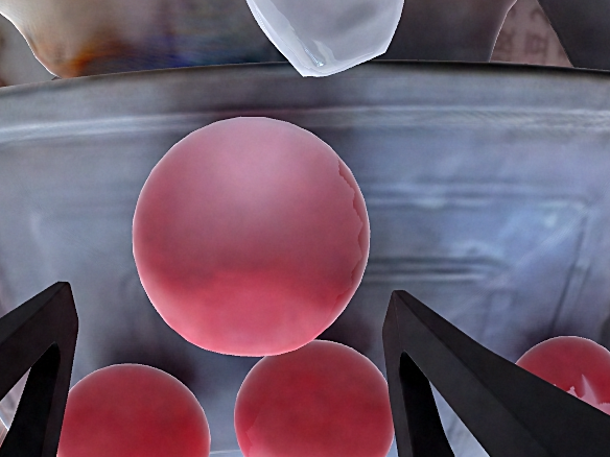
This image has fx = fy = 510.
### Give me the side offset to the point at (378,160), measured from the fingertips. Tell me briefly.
Probably 4.3 centimeters right.

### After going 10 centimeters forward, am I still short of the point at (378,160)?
no

